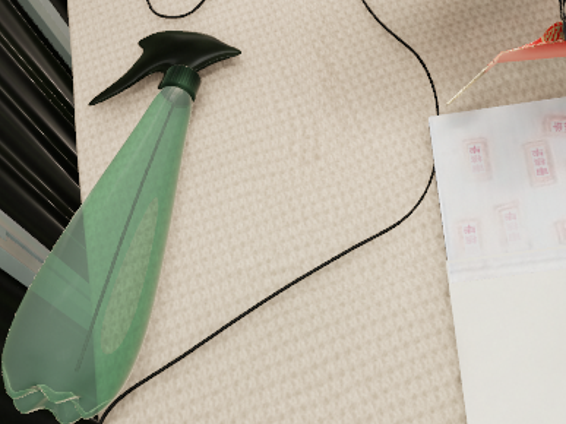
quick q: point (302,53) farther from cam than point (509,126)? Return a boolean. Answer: true
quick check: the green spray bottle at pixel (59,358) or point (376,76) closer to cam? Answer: the green spray bottle at pixel (59,358)
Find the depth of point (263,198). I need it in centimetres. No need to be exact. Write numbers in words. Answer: sixty-two centimetres
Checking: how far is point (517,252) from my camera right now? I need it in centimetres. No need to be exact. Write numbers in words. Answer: fifty-three centimetres
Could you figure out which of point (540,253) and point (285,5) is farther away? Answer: point (285,5)
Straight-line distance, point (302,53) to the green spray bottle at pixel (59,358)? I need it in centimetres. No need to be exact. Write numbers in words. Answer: thirty-four centimetres
